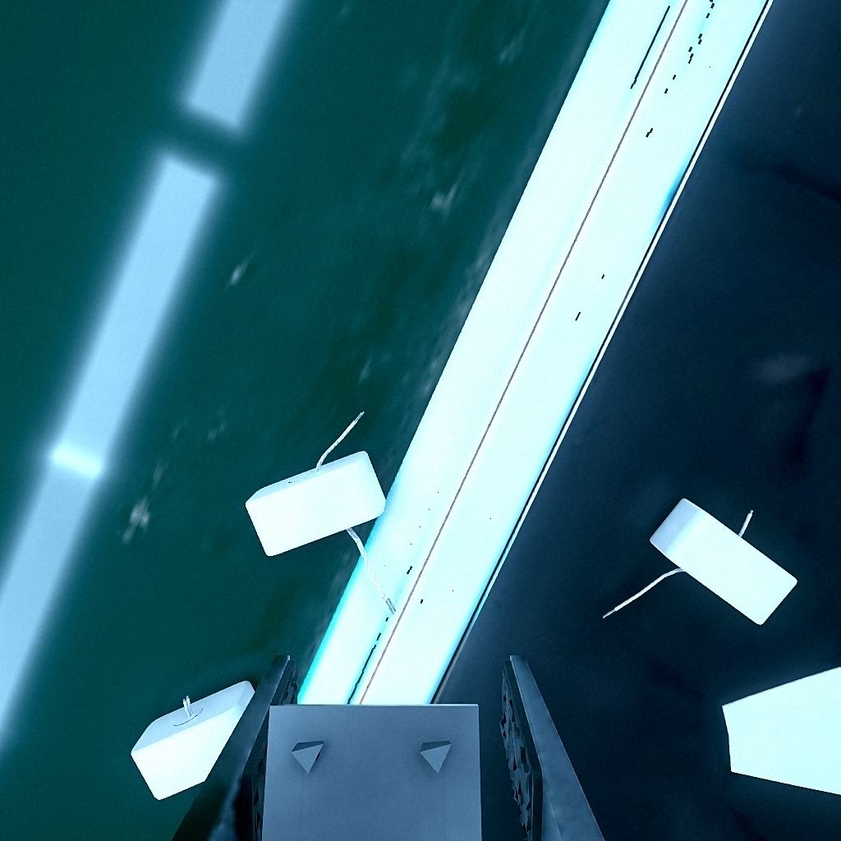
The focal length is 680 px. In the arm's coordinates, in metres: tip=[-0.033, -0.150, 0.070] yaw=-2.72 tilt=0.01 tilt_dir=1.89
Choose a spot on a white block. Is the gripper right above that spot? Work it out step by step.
White block: at (326, 504)
Spot straight below the gripper: (402, 643)
Offset right in the picture ≈ -0.022 m
Offset up in the picture ≈ 0.053 m
Picture right, in the arm's axes = (cos(yaw), sin(yaw)) = (cos(-2.72), sin(-2.72)) = (-0.912, -0.409)
Picture up, in the arm's axes = (-sin(yaw), cos(yaw)) = (0.409, -0.912)
Move = offset right × picture right + offset up × picture up = -0.022 × (-0.912, -0.409) + 0.053 × (0.409, -0.912) = (0.042, -0.039) m
Target = tip + move = (-0.033, -0.150) + (0.042, -0.039) = (0.009, -0.189) m
Distance to move = √(0.042² + (-0.039)²) = 0.057 m
Lined up (within 0.02 m)? 0.057 ≥ 0.02, so no
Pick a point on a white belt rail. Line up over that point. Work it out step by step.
White belt rail: at (524, 416)
Spot straight below the gripper: (402, 643)
Offset right in the picture ≈ 0.039 m
Offset up in the picture ≈ 0.077 m
Picture right, in the arm's axes = (cos(yaw), sin(yaw)) = (cos(-2.72), sin(-2.72)) = (-0.912, -0.409)
Picture up, in the arm's axes = (-sin(yaw), cos(yaw)) = (0.409, -0.912)
Move = offset right × picture right + offset up × picture up = 0.039 × (-0.912, -0.409) + 0.077 × (0.409, -0.912) = (-0.004, -0.086) m
Target = tip + move = (-0.033, -0.150) + (-0.004, -0.086) = (-0.037, -0.236) m
Distance to move = √((-0.004)² + (-0.086)²) = 0.086 m
Lined up already (within 0.02 m)? 0.086 ≥ 0.02, so no
